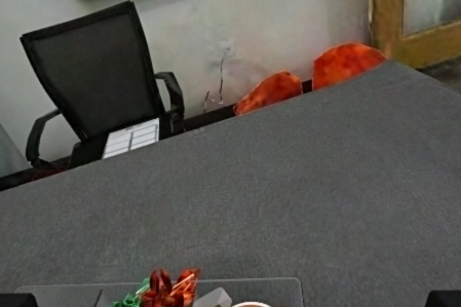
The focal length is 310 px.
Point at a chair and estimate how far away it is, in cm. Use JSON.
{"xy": [89, 80], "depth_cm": 128.2}
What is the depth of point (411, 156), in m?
0.472
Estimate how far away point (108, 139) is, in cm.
131.8
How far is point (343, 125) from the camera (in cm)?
57.5
